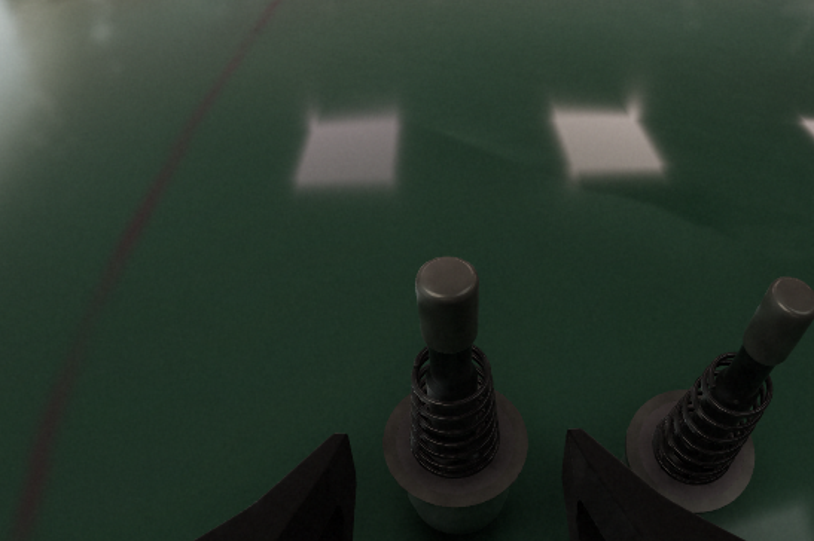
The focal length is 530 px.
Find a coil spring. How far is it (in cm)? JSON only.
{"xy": [487, 384], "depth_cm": 8.6}
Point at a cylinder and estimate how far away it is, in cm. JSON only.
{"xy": [465, 503], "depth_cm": 9.5}
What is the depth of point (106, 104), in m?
0.292
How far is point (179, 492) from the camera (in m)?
0.120
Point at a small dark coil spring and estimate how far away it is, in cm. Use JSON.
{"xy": [712, 476], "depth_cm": 9.4}
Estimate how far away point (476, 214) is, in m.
0.212
